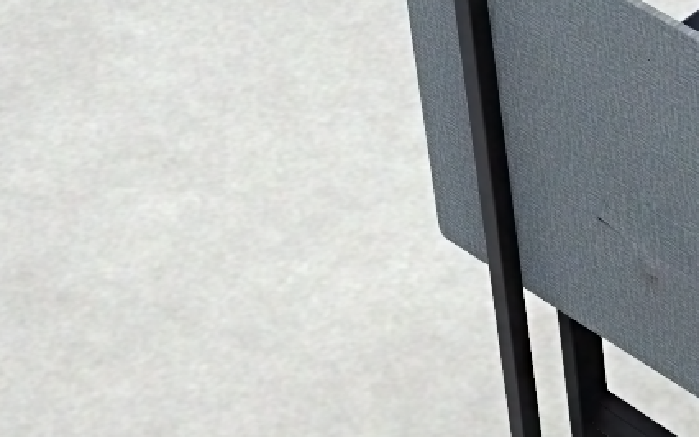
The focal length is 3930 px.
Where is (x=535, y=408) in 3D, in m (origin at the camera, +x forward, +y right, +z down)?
(3.704, 0.176, 0.179)

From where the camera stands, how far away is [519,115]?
3444 millimetres

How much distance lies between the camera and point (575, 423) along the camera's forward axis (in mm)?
3755

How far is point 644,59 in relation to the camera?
324.2cm

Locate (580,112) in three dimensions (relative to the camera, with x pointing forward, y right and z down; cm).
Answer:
(336.3, 19.8, -9.1)

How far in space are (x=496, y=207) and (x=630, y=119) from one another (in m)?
0.249

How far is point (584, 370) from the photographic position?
370.5 cm

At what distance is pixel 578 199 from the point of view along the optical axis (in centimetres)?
344.5

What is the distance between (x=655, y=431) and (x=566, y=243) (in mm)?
274

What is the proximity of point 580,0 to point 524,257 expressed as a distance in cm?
37.7

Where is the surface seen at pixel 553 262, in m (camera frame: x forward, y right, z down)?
(3.537, 0.184, 0.039)

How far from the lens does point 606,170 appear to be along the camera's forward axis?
3.382 m

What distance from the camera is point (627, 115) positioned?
3308mm

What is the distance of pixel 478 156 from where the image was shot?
3492 mm

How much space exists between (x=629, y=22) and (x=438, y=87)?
33.6 centimetres

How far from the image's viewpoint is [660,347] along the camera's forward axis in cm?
347.5
